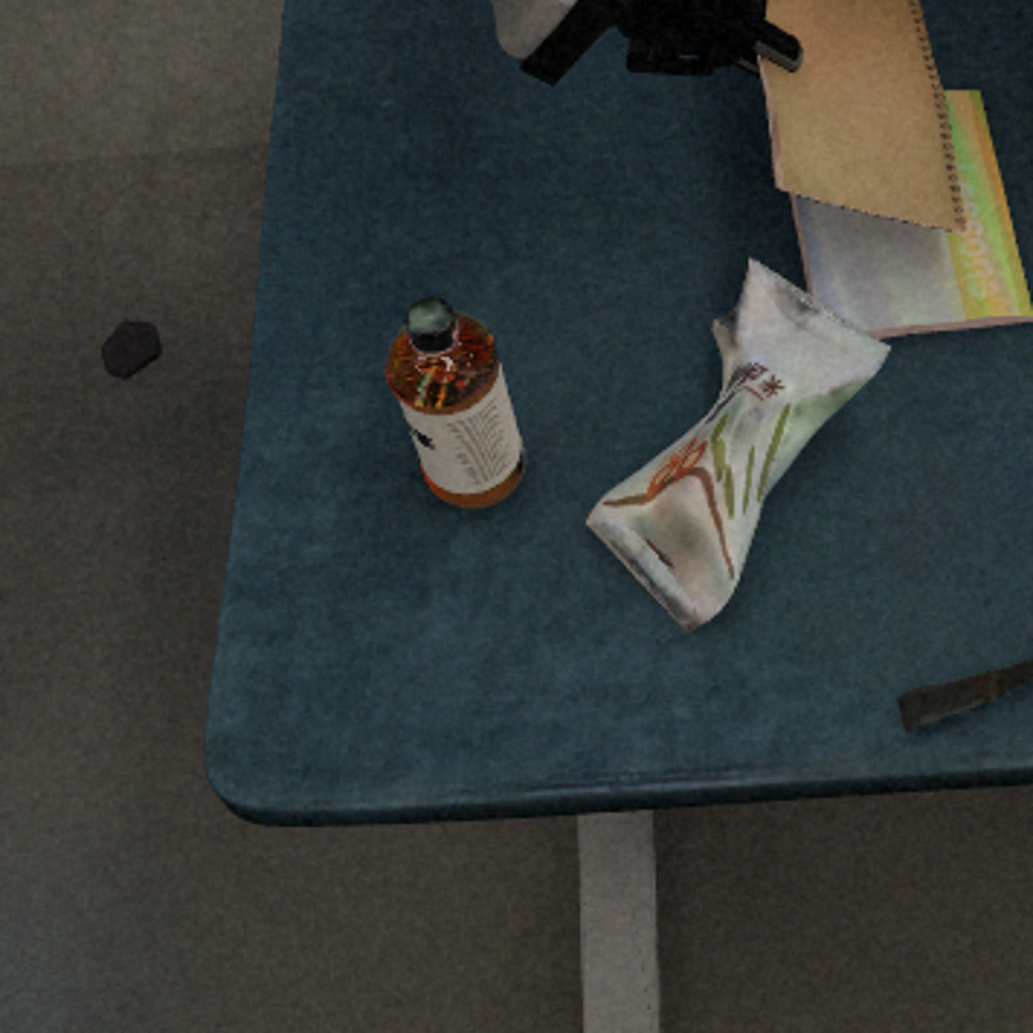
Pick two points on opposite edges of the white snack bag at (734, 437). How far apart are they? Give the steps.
Real size ≈ 21.4 cm
Endpoints: (641, 583), (821, 304)
Size in the image = √((821 − 641)² + (583 − 304)²) = 332 px
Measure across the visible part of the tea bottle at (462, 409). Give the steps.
Real size ≈ 6.3 cm
Endpoints: (409, 425), (507, 396)
Size in the image = √((507 − 409)² + (425 − 396)²) = 102 px
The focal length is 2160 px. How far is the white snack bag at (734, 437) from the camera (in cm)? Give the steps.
Depth = focal length × real size ÷ size in the image = 2160 × 21.4 ÷ 332 = 139.2 cm
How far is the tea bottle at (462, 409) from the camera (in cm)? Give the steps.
Depth = focal length × real size ÷ size in the image = 2160 × 6.3 ÷ 102 = 133.4 cm
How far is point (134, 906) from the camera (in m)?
2.059
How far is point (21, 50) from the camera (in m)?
2.724
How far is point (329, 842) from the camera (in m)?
2.083
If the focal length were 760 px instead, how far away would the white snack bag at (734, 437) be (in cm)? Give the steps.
Depth = focal length × real size ÷ size in the image = 760 × 21.4 ÷ 332 = 49.0 cm
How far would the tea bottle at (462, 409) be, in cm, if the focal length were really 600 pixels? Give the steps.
Depth = focal length × real size ÷ size in the image = 600 × 6.3 ÷ 102 = 37.1 cm
